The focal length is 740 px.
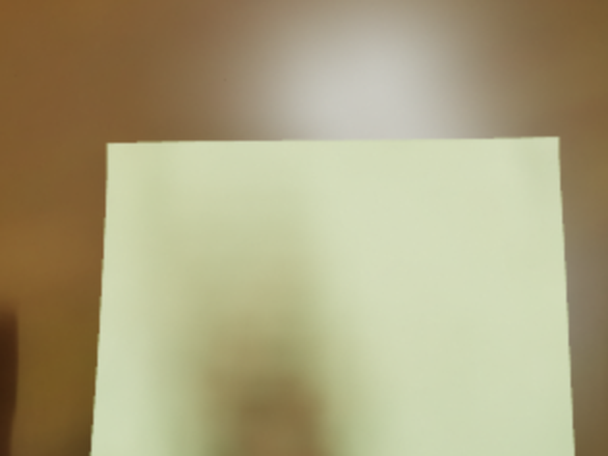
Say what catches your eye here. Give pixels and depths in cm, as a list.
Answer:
- yellow-green sticky note [378,340]: 12.3 cm

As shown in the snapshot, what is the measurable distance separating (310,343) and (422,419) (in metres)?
0.022

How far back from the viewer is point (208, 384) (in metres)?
0.123

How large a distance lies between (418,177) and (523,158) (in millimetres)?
18

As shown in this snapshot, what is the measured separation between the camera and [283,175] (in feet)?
0.406

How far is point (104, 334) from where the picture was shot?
0.409 ft

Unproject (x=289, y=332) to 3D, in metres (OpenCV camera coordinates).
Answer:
(-0.002, 0.017, 0.123)

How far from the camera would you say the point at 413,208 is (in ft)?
0.401

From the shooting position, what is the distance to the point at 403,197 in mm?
123

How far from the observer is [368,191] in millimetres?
123

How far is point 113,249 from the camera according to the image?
12.6cm

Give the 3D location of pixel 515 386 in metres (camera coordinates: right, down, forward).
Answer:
(0.034, 0.025, 0.120)

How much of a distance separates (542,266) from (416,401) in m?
0.030

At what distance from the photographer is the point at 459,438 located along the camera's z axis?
121 millimetres
